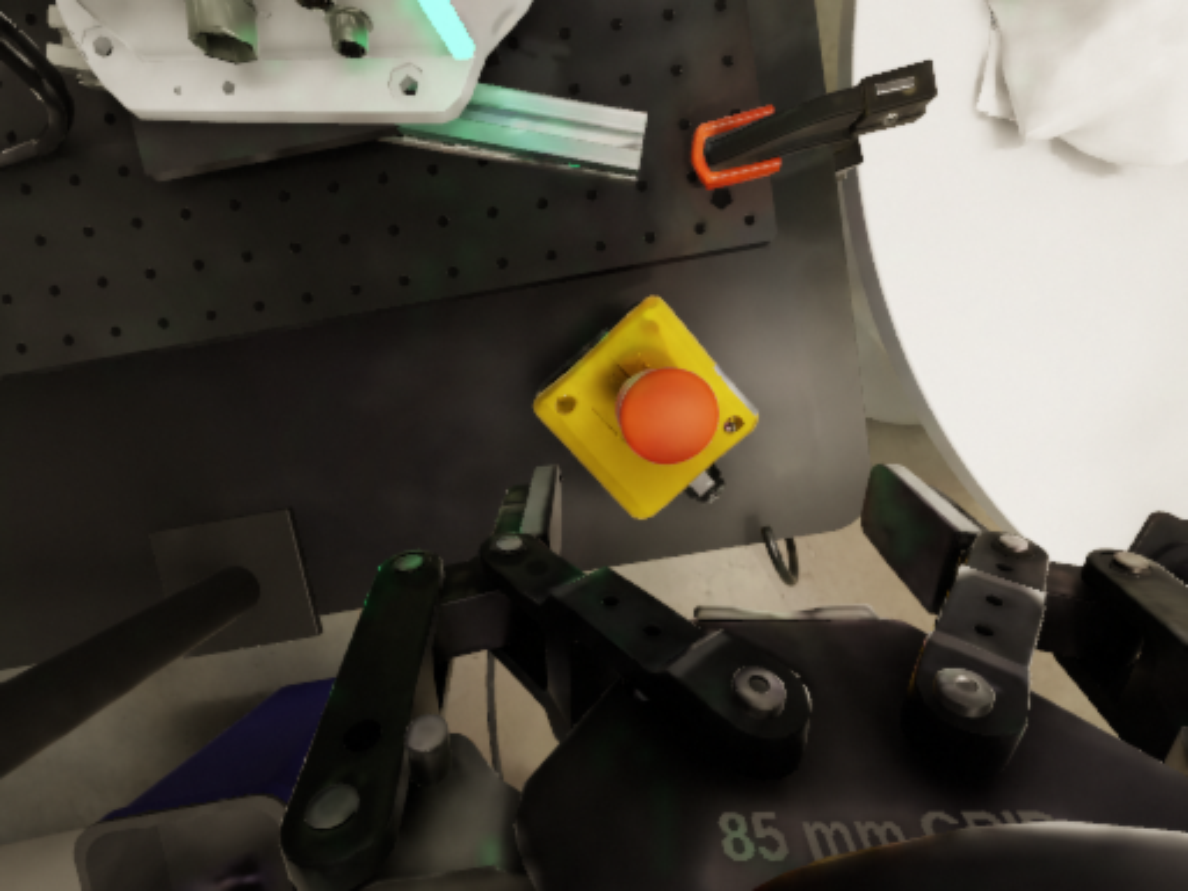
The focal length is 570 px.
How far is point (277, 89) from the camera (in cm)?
25.0
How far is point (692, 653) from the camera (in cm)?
7.6
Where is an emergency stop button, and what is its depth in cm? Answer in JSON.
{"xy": [636, 430], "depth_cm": 21.1}
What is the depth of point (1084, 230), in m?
0.376
